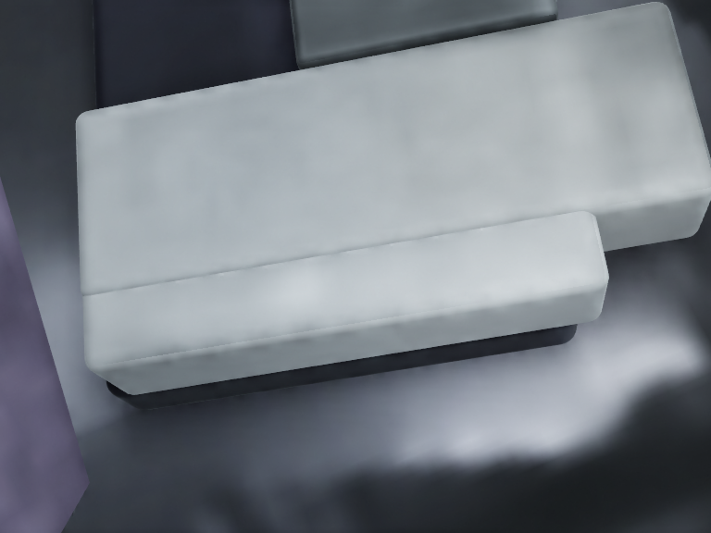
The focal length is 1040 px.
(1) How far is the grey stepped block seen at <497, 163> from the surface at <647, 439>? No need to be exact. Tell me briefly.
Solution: Approximately 7 centimetres.
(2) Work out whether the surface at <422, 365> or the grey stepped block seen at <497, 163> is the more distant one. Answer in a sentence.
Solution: The surface at <422, 365> is further away.
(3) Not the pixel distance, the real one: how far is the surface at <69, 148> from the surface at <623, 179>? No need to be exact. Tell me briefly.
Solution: Around 14 centimetres.
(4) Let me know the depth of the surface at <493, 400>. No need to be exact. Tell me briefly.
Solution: 22 centimetres from the camera.
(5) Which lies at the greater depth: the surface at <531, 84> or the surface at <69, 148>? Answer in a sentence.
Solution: The surface at <69, 148> is deeper.
